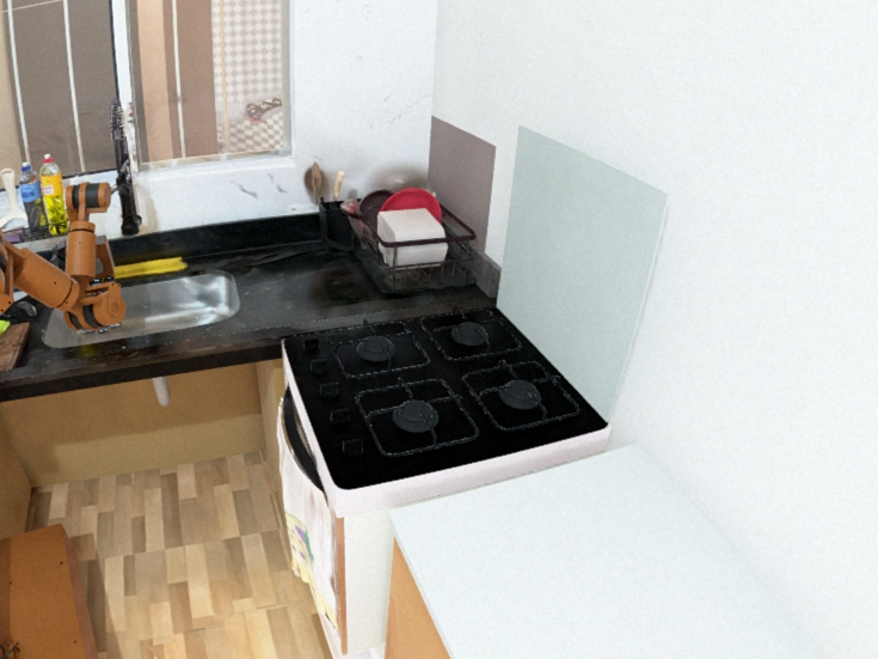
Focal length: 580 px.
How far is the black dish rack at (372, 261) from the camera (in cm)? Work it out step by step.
True size ~ 43.9 cm
Edges: (326, 248), (468, 248)
Apparent size = 468 - 326 = 142 px
Depth = focal length * true size / apparent size = 580 * 43.9 / 142 = 179.3 cm
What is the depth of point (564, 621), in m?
0.783
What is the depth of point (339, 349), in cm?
134.9
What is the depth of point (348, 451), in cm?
105.0
